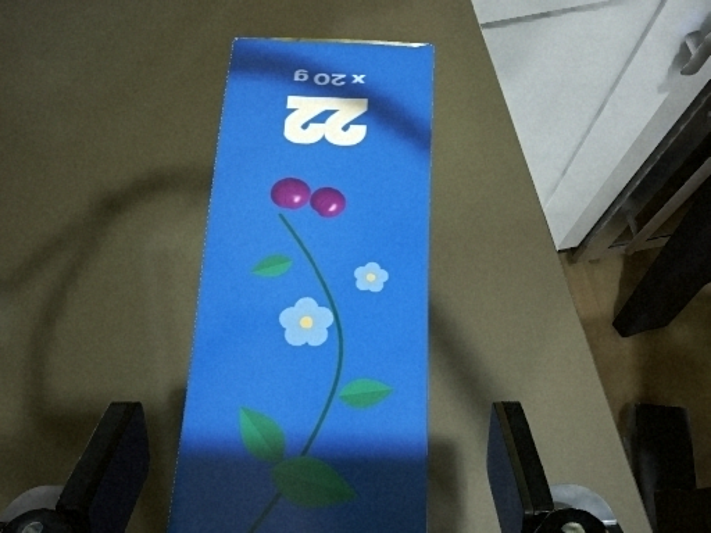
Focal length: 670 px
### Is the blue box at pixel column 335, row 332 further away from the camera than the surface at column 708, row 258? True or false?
false

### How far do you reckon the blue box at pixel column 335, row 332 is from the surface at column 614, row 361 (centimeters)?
119.6 centimeters

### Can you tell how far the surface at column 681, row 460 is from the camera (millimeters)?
1094 millimeters

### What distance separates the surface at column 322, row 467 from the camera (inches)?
5.7 inches

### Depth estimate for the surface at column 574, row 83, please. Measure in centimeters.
63.7 centimeters

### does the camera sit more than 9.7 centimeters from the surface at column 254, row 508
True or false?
true

